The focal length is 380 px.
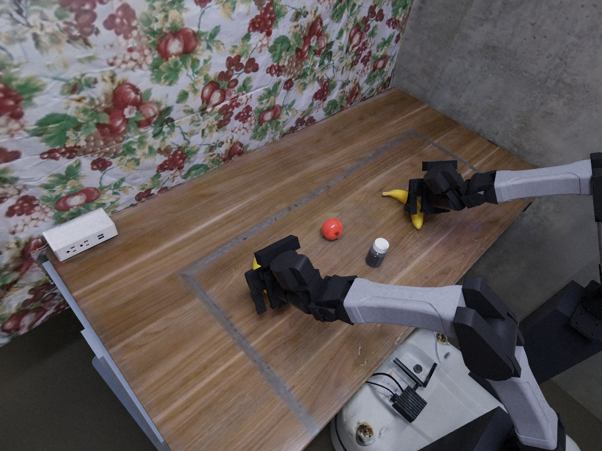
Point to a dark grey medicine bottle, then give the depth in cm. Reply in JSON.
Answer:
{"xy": [375, 259], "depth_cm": 97.3}

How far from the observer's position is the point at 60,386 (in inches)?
58.38

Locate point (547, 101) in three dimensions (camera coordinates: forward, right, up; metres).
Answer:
(1.302, 0.852, 0.427)

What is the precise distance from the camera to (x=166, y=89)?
0.851 m

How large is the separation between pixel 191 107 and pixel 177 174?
0.710ft

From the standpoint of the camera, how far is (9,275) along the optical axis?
88.5 centimetres

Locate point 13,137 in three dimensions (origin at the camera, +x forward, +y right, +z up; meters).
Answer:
(0.689, -0.525, 0.161)

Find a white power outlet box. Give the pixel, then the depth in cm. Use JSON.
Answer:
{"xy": [68, 241], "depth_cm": 87.2}

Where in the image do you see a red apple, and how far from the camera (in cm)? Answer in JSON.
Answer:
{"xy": [331, 231], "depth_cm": 100.8}

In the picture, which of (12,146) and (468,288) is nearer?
(468,288)

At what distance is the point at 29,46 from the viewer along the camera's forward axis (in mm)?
615

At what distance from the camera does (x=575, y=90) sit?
1.230 meters

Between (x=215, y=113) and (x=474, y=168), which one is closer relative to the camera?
(x=215, y=113)

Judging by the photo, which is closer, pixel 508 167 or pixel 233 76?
pixel 233 76

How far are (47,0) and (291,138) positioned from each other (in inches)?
32.34

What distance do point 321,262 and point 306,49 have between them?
2.133 ft

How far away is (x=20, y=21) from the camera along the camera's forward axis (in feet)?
1.924

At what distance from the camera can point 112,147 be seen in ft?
2.791

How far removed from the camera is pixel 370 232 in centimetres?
108.7

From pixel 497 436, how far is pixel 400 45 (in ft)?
4.668
